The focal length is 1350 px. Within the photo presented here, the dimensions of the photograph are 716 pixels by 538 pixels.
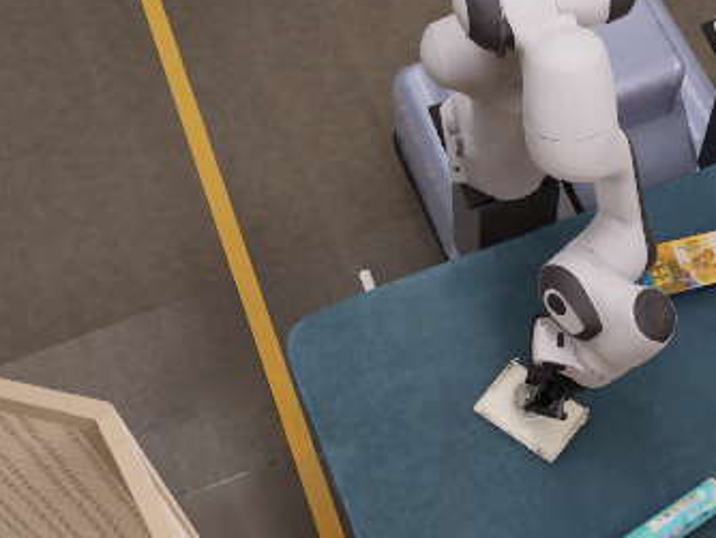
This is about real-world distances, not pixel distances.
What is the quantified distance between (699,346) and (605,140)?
0.592 metres

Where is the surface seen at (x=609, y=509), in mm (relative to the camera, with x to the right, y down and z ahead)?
(363, 346, 1934)

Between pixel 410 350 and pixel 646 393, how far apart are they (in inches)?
14.28

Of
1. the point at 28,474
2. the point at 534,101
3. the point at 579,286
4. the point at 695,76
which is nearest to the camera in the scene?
the point at 28,474

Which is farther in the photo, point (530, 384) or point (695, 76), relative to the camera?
point (695, 76)

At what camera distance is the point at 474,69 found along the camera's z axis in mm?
1857

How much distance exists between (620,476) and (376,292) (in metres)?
0.472

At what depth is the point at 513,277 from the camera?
211.0cm

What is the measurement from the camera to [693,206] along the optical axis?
7.028ft

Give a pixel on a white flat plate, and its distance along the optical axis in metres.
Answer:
(554, 434), 1.988 metres

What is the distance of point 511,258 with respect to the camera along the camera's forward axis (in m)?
2.126

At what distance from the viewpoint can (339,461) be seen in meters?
1.998

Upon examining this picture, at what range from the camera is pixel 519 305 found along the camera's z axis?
208.8cm

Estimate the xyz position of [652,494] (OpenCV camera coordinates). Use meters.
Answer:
(0.427, 0.326, 1.939)

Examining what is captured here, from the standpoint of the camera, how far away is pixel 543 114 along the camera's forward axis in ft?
5.048

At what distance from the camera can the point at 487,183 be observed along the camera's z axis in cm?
214.8

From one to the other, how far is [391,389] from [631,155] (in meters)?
0.574

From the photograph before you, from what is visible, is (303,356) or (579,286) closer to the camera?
(579,286)
